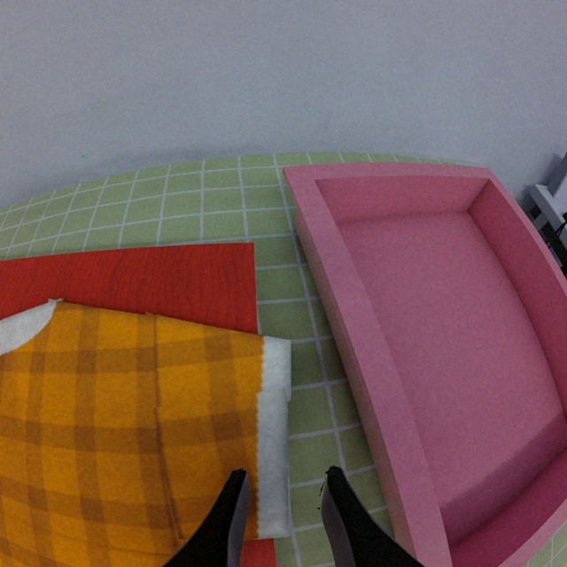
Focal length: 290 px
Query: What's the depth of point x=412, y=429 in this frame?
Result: 13.9 centimeters.
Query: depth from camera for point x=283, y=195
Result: 31.7 centimeters.
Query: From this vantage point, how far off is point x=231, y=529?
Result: 6.5 centimeters.
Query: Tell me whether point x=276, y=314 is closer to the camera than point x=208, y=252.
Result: Nope.
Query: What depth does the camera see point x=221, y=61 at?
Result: 24.4 centimeters.
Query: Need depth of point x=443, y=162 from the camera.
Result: 40.1 centimeters.
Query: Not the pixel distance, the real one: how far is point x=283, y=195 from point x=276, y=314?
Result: 14.7 centimeters.
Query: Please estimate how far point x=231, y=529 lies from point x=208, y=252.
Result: 15.2 centimeters.
